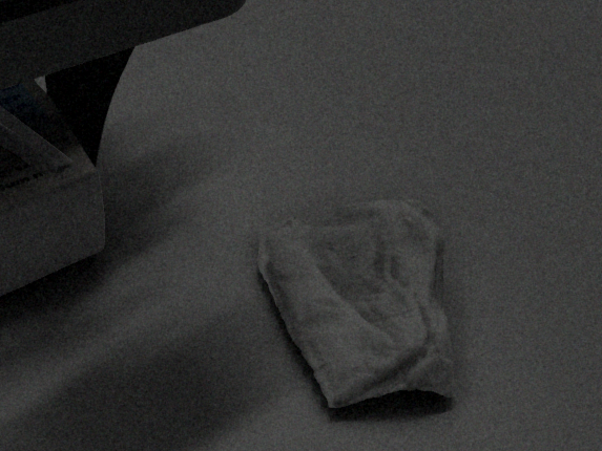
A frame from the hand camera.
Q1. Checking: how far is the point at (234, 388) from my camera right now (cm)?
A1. 31.6 centimeters.

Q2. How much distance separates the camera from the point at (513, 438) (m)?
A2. 0.316 meters.

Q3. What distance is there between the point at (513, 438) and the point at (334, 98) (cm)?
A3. 15.2 centimeters.

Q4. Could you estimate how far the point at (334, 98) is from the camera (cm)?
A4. 40.4 centimeters.

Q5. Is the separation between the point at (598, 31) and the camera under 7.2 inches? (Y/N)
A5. N.

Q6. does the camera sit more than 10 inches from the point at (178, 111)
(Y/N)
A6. Y.

